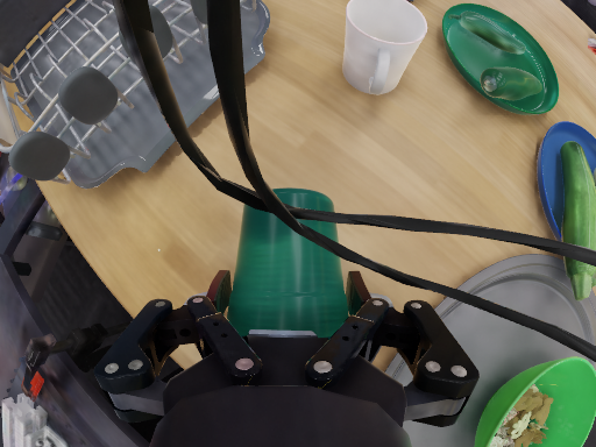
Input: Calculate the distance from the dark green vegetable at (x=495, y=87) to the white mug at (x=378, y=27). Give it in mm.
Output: 132 millimeters or so.
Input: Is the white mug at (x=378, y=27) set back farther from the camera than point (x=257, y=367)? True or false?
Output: true
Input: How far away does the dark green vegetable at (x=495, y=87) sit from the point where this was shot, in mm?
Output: Maybe 226 millimeters.
